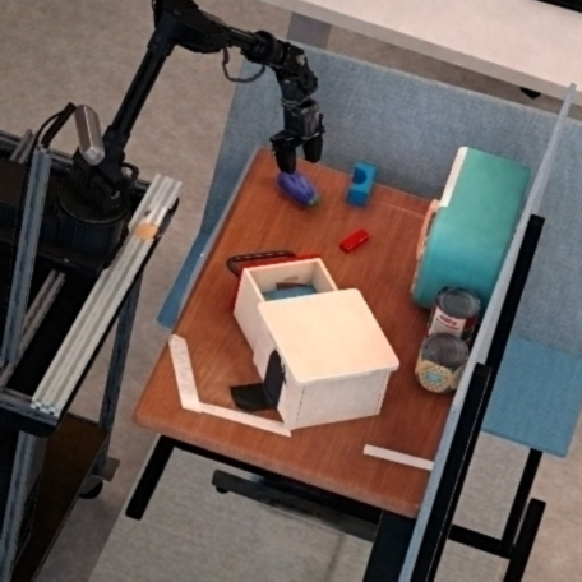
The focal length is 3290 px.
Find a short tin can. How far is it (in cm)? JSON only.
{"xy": [448, 356], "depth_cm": 444.6}
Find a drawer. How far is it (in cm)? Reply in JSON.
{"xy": [255, 280], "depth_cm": 445.9}
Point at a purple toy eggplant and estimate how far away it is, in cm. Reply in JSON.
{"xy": [308, 195], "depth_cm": 466.3}
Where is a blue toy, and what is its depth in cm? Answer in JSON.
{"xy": [359, 190], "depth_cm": 469.0}
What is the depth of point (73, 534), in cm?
504.9
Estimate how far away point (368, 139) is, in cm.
476.9
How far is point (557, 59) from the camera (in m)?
4.966
